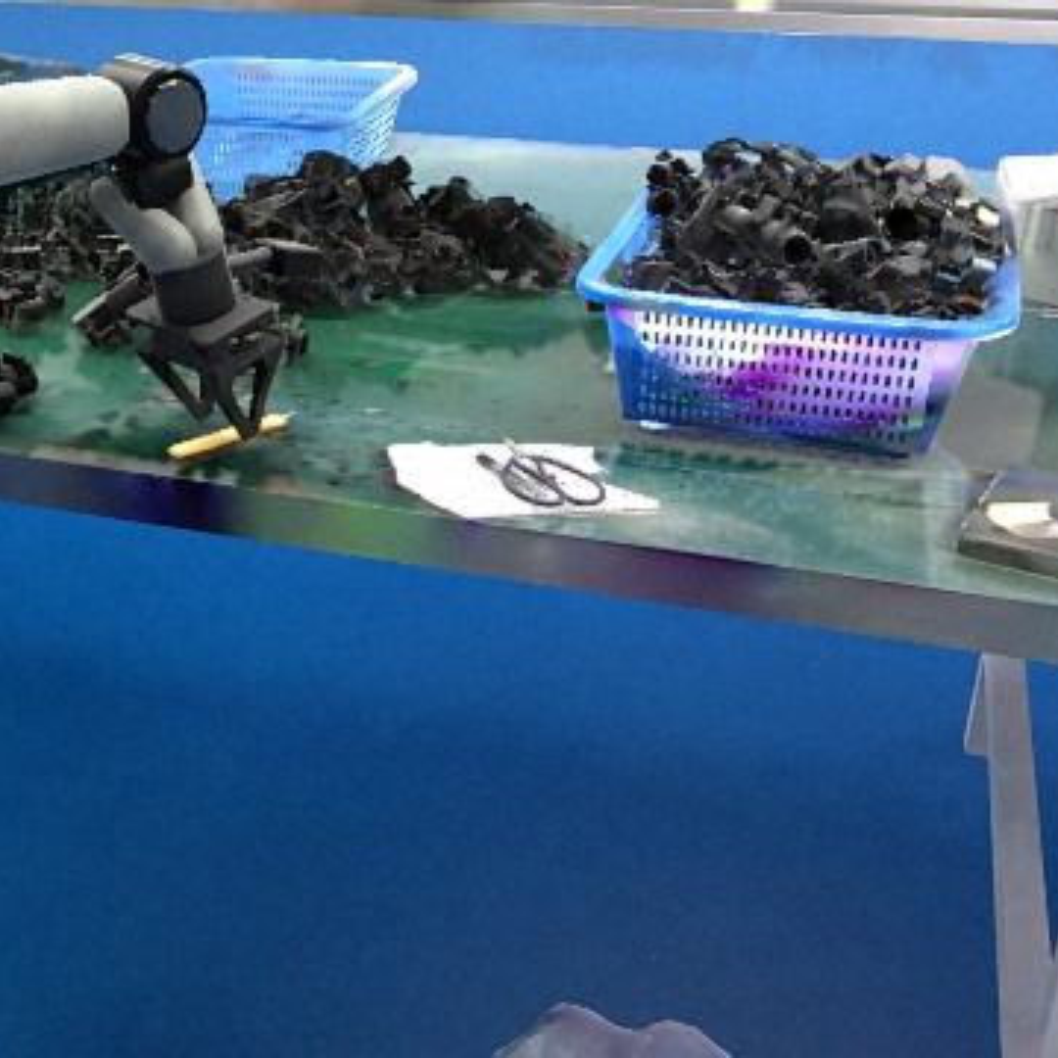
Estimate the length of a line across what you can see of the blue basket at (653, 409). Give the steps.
Actual size ~ 27.2 cm
Edges: (608, 319), (1013, 329)
Size in pixels = sqrt((1013 - 608)**2 + (329 - 319)**2) = 405 px
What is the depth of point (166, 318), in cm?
113.6
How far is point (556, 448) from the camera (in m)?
1.183
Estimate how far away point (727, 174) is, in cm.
138.8
